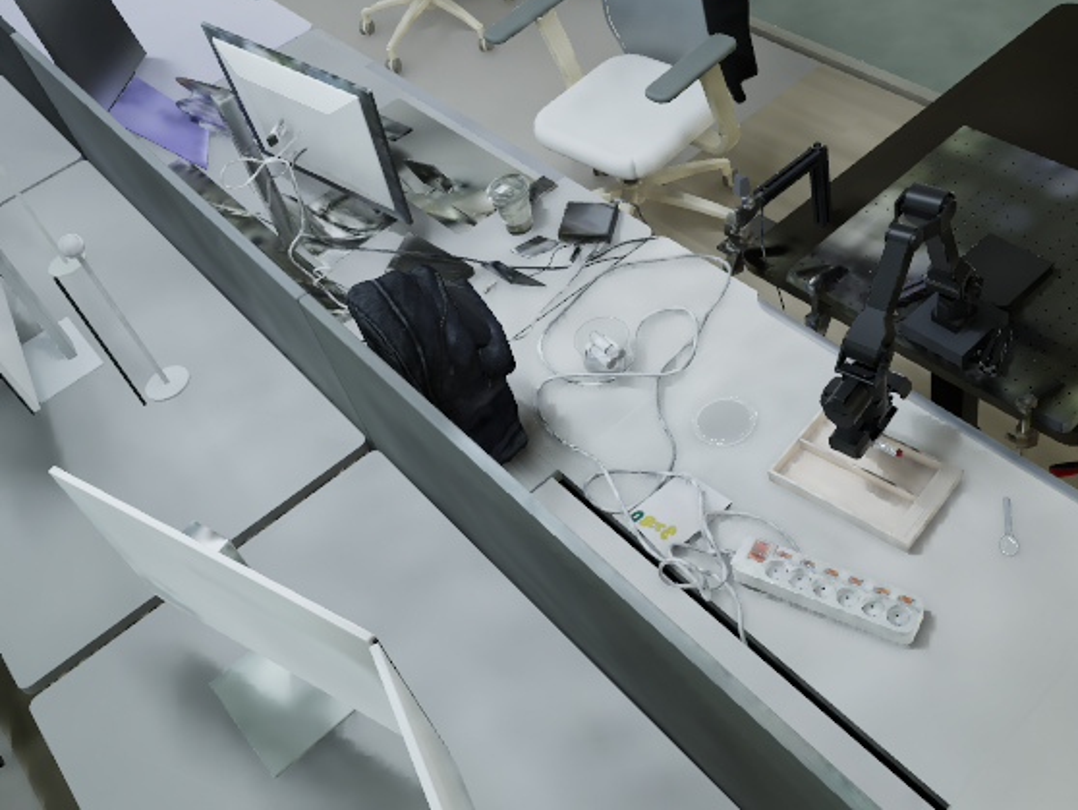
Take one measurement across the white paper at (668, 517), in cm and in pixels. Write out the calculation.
Physical span ≈ 12.8 cm
Endpoints: (646, 537), (697, 492)
Apparent span = √((697 − 646)² + (537 − 492)²) = 68 px
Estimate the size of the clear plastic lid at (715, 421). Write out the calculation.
Physical span ≈ 12.3 cm
Endpoints: (691, 421), (755, 421)
Apparent span = 755 − 691 = 64 px
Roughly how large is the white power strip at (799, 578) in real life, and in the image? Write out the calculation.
Physical span ≈ 34.3 cm
Endpoints: (722, 550), (919, 623)
Apparent span = √((919 − 722)² + (623 − 550)²) = 210 px
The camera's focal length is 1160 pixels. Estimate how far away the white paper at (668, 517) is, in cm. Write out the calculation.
Distance from the camera = focal length × physical span / apparent span = 1160 × 12.8 / 68 = 218.4 cm
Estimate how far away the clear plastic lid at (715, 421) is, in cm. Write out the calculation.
Distance from the camera = focal length × physical span / apparent span = 1160 × 12.3 / 64 = 222.9 cm
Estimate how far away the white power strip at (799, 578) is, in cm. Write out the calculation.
Distance from the camera = focal length × physical span / apparent span = 1160 × 34.3 / 210 = 189.5 cm
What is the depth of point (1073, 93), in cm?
268.2
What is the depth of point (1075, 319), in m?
2.182
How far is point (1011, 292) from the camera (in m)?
2.220
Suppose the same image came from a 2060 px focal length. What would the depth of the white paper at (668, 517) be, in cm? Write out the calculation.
Distance from the camera = focal length × physical span / apparent span = 2060 × 12.8 / 68 = 387.8 cm
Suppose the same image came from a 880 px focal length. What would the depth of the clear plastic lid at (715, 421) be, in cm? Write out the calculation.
Distance from the camera = focal length × physical span / apparent span = 880 × 12.3 / 64 = 169.1 cm
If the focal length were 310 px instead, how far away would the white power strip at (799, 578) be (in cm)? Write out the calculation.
Distance from the camera = focal length × physical span / apparent span = 310 × 34.3 / 210 = 50.6 cm
